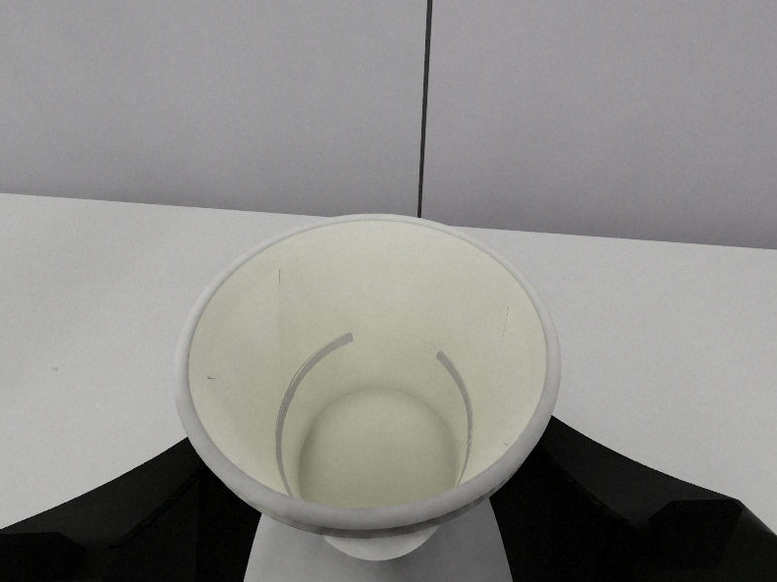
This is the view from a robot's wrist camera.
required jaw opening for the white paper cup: 7 cm
